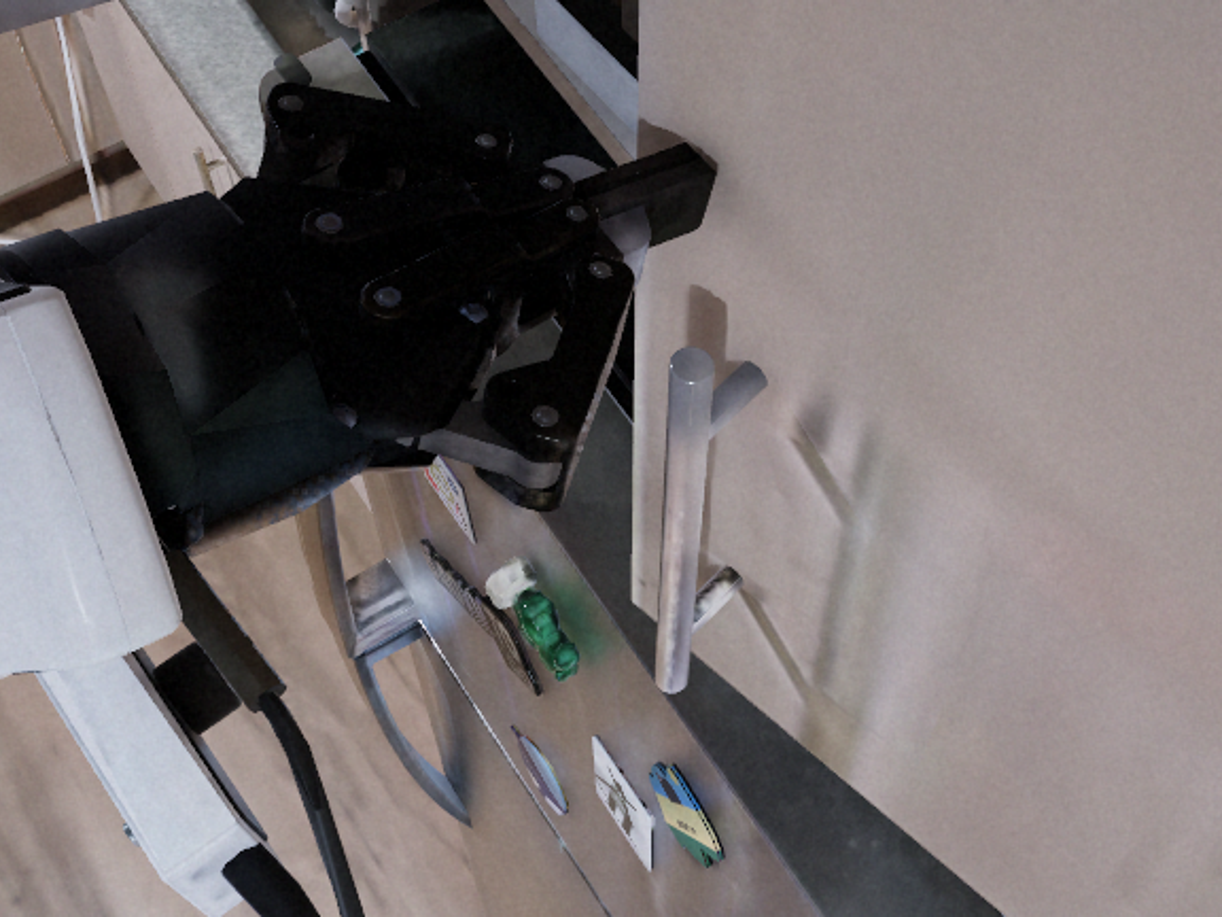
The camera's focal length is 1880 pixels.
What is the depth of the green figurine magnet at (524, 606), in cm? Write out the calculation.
True span ~ 6.4 cm
Opposite edges: (501, 564), (566, 681)
Span in pixels = sqrt((566 - 501)**2 + (681 - 564)**2) = 134 px
Depth = focal length * true span / span in pixels = 1880 * 6.4 / 134 = 89.8 cm
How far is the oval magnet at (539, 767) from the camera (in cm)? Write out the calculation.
True span ~ 5.8 cm
Opposite edges: (523, 734), (563, 814)
Span in pixels = sqrt((563 - 523)**2 + (814 - 734)**2) = 89 px
Depth = focal length * true span / span in pixels = 1880 * 5.8 / 89 = 122.5 cm
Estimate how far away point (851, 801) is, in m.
0.77
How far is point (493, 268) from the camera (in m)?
0.43
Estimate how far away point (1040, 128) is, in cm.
37.9
